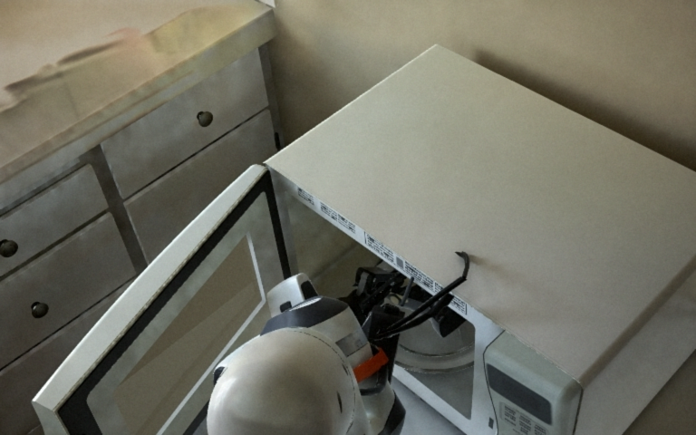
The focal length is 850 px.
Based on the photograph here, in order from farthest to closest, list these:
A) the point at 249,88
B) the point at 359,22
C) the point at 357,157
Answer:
the point at 249,88, the point at 359,22, the point at 357,157

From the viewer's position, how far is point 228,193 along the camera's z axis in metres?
1.127

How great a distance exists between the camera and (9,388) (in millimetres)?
1699

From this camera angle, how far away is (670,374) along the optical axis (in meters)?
1.200

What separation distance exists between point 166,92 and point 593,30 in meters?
0.791

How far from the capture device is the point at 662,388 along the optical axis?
47.97 inches

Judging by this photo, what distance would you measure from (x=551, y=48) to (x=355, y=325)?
21.49 inches

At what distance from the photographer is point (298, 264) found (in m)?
1.296

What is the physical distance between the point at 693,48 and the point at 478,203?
33.0 cm

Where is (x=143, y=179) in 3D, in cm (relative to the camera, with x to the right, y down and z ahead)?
(-40.4, -7.4, 168.5)

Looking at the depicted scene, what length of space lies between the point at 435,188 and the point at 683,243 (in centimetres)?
30.7

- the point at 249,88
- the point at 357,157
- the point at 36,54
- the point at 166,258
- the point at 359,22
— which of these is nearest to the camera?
the point at 166,258

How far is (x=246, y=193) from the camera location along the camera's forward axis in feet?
3.703

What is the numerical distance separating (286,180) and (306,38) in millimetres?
571

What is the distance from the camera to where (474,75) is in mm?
1257

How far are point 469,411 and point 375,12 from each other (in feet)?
2.271

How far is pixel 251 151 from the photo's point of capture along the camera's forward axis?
1872mm

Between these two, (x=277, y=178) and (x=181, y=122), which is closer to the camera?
(x=277, y=178)

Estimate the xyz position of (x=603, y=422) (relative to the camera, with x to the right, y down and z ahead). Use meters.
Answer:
(0.309, 0.249, 1.032)

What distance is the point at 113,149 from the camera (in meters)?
1.593

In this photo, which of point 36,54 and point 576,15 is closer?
point 576,15

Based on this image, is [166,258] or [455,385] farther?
[455,385]

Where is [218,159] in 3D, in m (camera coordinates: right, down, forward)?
(-0.274, -0.124, 1.809)
